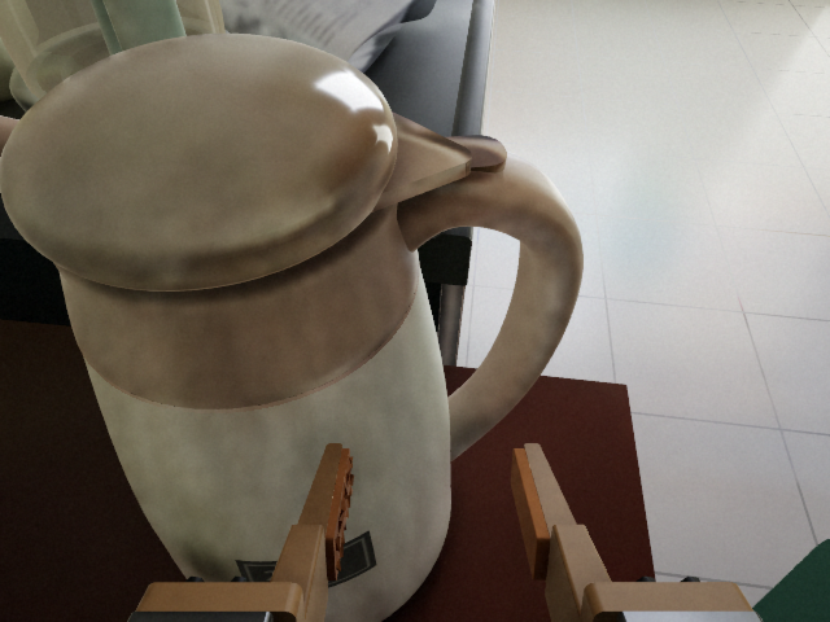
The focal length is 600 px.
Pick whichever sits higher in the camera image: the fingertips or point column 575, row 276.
point column 575, row 276

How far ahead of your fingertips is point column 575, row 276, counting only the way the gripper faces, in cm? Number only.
6.8

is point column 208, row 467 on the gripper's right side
no

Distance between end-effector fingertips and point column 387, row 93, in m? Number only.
0.365

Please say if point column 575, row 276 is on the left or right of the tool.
right

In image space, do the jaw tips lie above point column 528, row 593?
yes

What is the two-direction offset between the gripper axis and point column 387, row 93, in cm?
2.7 to the left; 8.2 up

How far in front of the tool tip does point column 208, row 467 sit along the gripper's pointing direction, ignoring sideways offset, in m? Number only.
0.013

